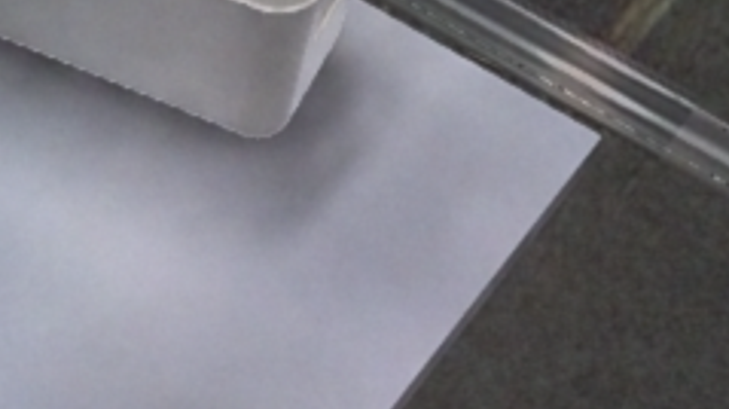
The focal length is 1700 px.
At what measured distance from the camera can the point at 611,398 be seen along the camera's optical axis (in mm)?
1513

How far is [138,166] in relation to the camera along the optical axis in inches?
29.10

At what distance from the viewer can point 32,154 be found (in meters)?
0.74

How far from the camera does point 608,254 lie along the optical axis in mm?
1609

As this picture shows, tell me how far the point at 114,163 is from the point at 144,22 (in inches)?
2.66

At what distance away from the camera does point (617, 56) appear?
176.6 cm

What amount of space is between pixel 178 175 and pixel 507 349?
831 mm

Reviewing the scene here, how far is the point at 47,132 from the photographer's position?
0.74m

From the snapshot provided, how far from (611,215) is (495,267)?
0.93m

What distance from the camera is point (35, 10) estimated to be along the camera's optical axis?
2.400 ft

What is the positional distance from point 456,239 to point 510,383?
0.79 meters

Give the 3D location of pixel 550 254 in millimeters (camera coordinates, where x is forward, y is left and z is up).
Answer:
(1600, -175, -47)

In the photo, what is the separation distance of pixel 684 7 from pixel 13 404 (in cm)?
128.7

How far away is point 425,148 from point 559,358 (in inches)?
31.35

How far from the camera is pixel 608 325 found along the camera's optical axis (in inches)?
61.43

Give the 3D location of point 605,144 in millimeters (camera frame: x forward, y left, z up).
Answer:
(1691, -239, 59)

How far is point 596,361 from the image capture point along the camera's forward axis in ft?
5.03

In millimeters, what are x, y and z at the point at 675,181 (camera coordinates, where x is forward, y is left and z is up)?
(1674, -305, 22)
